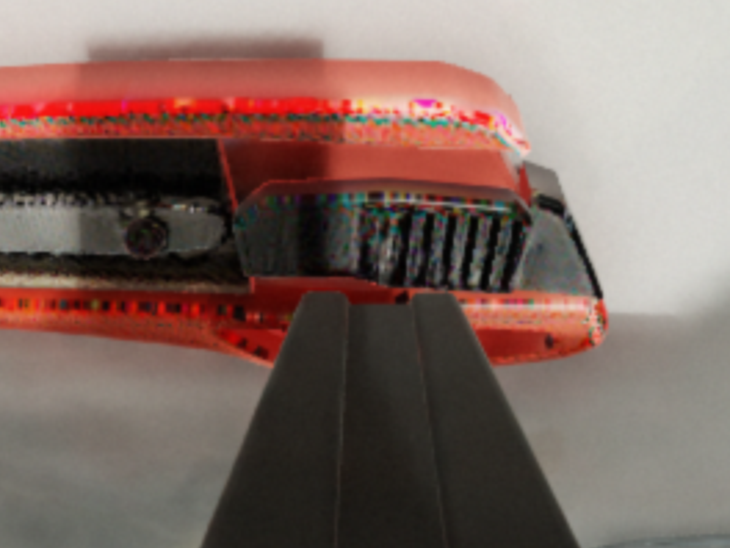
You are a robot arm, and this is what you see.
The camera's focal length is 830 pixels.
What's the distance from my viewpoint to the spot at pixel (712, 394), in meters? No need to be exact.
0.13m

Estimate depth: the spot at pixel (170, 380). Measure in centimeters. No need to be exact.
13cm

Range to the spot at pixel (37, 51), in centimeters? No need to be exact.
9cm

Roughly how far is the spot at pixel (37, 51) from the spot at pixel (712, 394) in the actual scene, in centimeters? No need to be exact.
11cm

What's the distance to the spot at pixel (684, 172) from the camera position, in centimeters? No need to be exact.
10cm

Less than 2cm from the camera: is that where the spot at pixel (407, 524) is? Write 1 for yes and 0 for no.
0

